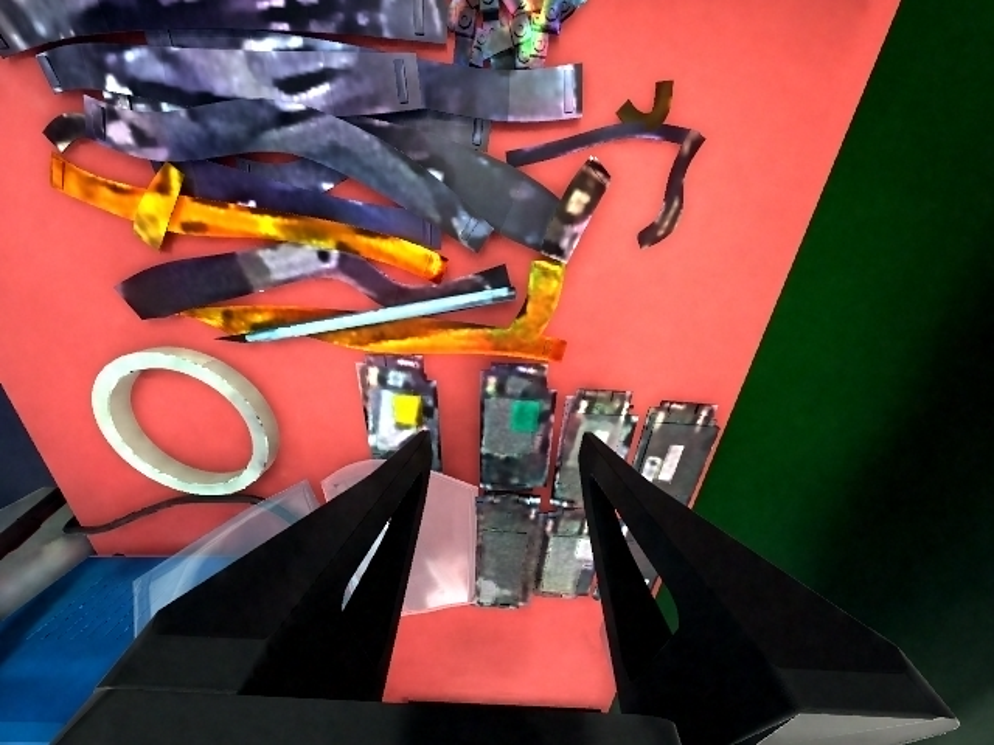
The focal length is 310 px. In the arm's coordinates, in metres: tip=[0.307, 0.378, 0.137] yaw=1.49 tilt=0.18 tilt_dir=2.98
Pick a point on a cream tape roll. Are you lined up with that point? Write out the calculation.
Cream tape roll: at (115, 424)
Going straight down, the gripper lands at: (503, 374)
Gap right in the image ~ -0.236 m
Gap up in the image ~ -0.038 m
Image right, in the arm's axes = (cos(yaw), sin(yaw)) = (cos(1.49), sin(1.49)) = (0.081, 0.997)
Image up, in the arm's axes = (-sin(yaw), cos(yaw)) = (-0.997, 0.081)
Move = gap right * image right + gap up * image up = -0.236 * (0.081, 0.997) + (-0.038) * (-0.997, 0.081) = (0.019, -0.238) m
Target = tip + move = (0.307, 0.378) + (0.019, -0.238) = (0.326, 0.140) m
Length of the move = sqrt(0.019**2 + (-0.238)**2) = 0.239 m
Lined up (within 0.02 m)? 0.239 >= 0.02, so no
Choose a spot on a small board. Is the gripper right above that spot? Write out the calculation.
Small board: at (510, 466)
Going straight down, the gripper lands at: (503, 374)
Gap right in the image ~ 0.007 m
Gap up in the image ~ -0.068 m
Image right, in the arm's axes = (cos(yaw), sin(yaw)) = (cos(1.49), sin(1.49)) = (0.081, 0.997)
Image up, in the arm's axes = (-sin(yaw), cos(yaw)) = (-0.997, 0.081)
Move = gap right * image right + gap up * image up = 0.007 * (0.081, 0.997) + (-0.068) * (-0.997, 0.081) = (0.068, 0.001) m
Target = tip + move = (0.307, 0.378) + (0.068, 0.001) = (0.375, 0.379) m
Length of the move = sqrt(0.068**2 + 0.001**2) = 0.068 m
Lined up (within 0.02 m)? 0.068 >= 0.02, so no
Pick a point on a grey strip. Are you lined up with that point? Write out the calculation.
Grey strip: at (396, 89)
Going straight down, the gripper lands at: (503, 374)
Gap right in the image ~ -0.049 m
Gap up in the image ~ 0.129 m
Image right, in the arm's axes = (cos(yaw), sin(yaw)) = (cos(1.49), sin(1.49)) = (0.081, 0.997)
Image up, in the arm's axes = (-sin(yaw), cos(yaw)) = (-0.997, 0.081)
Move = gap right * image right + gap up * image up = -0.049 * (0.081, 0.997) + 0.129 * (-0.997, 0.081) = (-0.133, -0.038) m
Target = tip + move = (0.307, 0.378) + (-0.133, -0.038) = (0.174, 0.340) m
Length of the move = sqrt((-0.133)**2 + (-0.038)**2) = 0.138 m
Lined up (within 0.02 m)? 0.138 >= 0.02, so no
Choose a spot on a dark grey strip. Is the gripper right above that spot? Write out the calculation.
Dark grey strip: at (160, 300)
Going straight down, the gripper lands at: (503, 374)
Gap right in the image ~ -0.186 m
Gap up in the image ~ 0.037 m
Image right, in the arm's axes = (cos(yaw), sin(yaw)) = (cos(1.49), sin(1.49)) = (0.081, 0.997)
Image up, in the arm's axes = (-sin(yaw), cos(yaw)) = (-0.997, 0.081)
Move = gap right * image right + gap up * image up = -0.186 * (0.081, 0.997) + 0.037 * (-0.997, 0.081) = (-0.052, -0.182) m
Target = tip + move = (0.307, 0.378) + (-0.052, -0.182) = (0.255, 0.196) m
Length of the move = sqrt((-0.052)**2 + (-0.182)**2) = 0.189 m
Lined up (within 0.02 m)? 0.189 >= 0.02, so no
